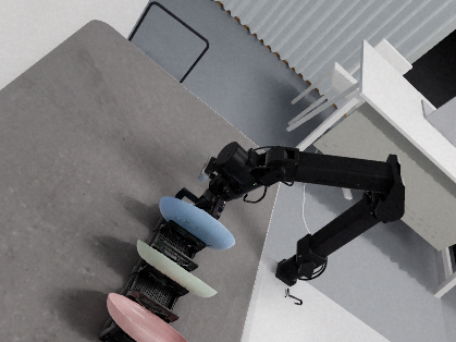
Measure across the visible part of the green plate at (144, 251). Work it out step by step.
Physical size ~ 17.4 cm
Opposite edges: (137, 247), (210, 296)
Apparent size = sqrt((210 - 137)**2 + (296 - 247)**2) = 88 px
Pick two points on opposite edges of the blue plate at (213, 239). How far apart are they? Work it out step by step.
Physical size ~ 18.8 cm
Opposite edges: (160, 199), (231, 246)
Apparent size = sqrt((231 - 160)**2 + (246 - 199)**2) = 85 px
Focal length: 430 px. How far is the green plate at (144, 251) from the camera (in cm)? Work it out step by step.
Depth = focal length * physical size / apparent size = 430 * 17.4 / 88 = 85.0 cm
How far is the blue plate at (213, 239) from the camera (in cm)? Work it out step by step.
Depth = focal length * physical size / apparent size = 430 * 18.8 / 85 = 95.1 cm
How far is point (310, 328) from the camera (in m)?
1.152
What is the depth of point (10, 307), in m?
0.751
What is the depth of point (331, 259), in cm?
270.2
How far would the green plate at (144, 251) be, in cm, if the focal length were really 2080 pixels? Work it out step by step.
Depth = focal length * physical size / apparent size = 2080 * 17.4 / 88 = 411.3 cm
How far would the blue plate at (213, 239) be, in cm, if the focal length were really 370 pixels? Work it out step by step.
Depth = focal length * physical size / apparent size = 370 * 18.8 / 85 = 81.8 cm
